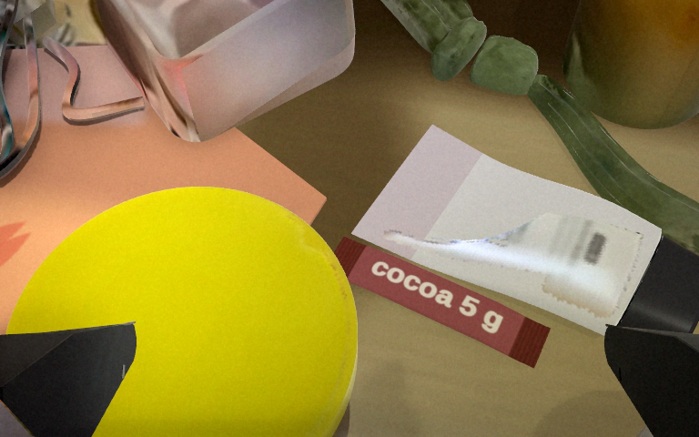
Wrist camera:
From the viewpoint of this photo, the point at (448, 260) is 0.29 m away.
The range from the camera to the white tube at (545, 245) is 0.28 m.
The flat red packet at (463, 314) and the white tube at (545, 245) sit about 0.04 m from each other.
